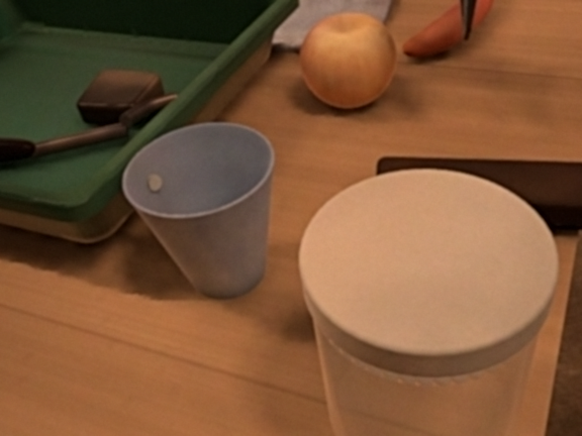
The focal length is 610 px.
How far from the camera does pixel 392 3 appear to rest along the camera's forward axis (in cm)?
57.2

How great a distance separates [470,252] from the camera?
7.78 inches

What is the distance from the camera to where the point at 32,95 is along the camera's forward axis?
20.72 inches

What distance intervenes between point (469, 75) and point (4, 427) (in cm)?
38.7

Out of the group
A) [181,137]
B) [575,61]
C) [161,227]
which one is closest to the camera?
[161,227]

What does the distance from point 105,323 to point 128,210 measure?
81mm

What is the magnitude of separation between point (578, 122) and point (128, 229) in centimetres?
30.5

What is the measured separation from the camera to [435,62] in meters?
0.49

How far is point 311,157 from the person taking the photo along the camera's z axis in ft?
1.37

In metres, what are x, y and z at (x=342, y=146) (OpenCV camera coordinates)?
(0.035, -0.049, 0.422)

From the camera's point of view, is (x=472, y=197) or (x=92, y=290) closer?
(x=472, y=197)

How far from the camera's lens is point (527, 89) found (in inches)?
17.55

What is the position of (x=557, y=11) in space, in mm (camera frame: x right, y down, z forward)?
(232, -180, 529)

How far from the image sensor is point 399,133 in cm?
42.5

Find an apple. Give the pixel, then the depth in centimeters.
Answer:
(330, 60), 41.7 centimeters

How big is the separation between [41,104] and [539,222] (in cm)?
43.3

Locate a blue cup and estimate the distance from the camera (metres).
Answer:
[196,194], 0.341 metres

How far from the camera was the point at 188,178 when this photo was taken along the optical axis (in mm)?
335

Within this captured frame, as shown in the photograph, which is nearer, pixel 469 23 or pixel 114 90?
pixel 469 23
